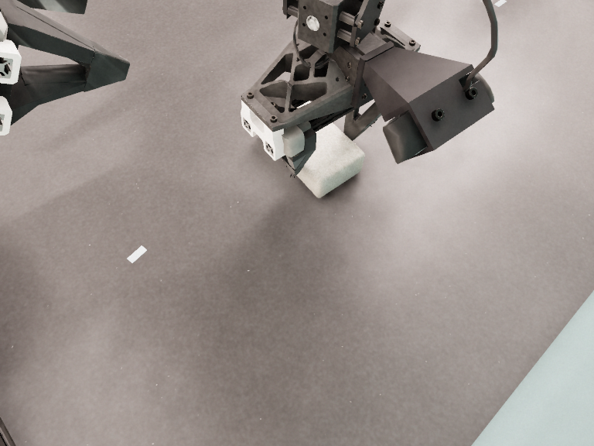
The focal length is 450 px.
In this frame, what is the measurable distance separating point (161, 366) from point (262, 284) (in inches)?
4.21

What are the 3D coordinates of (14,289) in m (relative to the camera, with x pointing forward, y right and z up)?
(0.400, -0.248, -0.059)

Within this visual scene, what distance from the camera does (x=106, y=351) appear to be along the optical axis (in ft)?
1.232

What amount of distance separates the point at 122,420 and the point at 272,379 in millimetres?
119

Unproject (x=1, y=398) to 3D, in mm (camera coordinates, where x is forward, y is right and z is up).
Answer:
(356, -232, -137)

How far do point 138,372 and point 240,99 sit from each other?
306 mm

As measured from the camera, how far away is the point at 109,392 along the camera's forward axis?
36.0 centimetres

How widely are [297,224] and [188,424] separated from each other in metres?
0.194

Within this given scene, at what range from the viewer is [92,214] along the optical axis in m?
0.439

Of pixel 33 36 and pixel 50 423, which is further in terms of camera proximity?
pixel 50 423

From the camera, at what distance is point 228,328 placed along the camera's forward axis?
386 millimetres

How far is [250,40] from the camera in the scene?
56.4cm

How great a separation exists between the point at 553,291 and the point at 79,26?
2.010 feet

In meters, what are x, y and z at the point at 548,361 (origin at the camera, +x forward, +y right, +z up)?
(0.357, 0.198, -0.108)

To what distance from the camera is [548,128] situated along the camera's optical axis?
19.62 inches

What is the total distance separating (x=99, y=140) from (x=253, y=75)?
18.7 cm

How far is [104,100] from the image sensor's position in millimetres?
510

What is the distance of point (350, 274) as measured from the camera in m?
0.411

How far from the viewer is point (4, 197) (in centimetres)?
44.9

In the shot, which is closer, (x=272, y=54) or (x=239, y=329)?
(x=239, y=329)

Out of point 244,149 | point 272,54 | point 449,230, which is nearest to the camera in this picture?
point 449,230

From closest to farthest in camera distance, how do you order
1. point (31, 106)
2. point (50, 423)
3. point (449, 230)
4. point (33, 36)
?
point (33, 36)
point (31, 106)
point (50, 423)
point (449, 230)

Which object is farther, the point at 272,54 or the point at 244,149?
the point at 272,54
